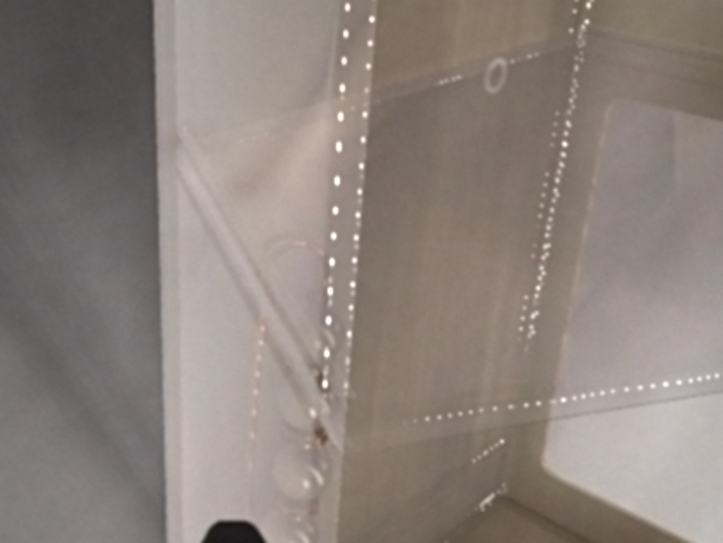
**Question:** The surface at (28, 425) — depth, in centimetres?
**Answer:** 15.8 centimetres.

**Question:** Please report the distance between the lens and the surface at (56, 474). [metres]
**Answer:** 0.166 metres.

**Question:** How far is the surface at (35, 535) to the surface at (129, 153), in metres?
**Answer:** 0.065 metres.

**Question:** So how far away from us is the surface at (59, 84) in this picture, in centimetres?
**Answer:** 14.4 centimetres.

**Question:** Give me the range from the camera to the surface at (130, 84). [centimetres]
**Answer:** 15.4 centimetres.

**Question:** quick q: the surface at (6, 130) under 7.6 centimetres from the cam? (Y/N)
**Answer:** N.

